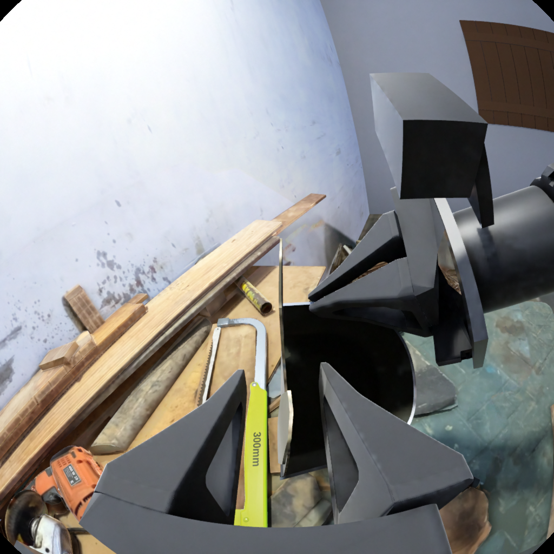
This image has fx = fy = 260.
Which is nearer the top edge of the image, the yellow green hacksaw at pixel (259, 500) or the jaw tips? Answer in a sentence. The jaw tips are nearer the top of the image than the yellow green hacksaw at pixel (259, 500).
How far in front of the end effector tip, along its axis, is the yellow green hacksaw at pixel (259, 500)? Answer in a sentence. I'd say 1.1 cm.
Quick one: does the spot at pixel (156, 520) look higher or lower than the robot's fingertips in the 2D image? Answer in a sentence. The spot at pixel (156, 520) is lower in the 2D image.
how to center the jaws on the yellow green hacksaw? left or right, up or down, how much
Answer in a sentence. The offset is 2.1 cm left and 20.5 cm down.
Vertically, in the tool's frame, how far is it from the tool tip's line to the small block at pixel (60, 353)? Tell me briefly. 15.3 cm down relative to the gripper axis.
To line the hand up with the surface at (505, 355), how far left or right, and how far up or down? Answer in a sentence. Go 33.2 cm right and 12.3 cm down.
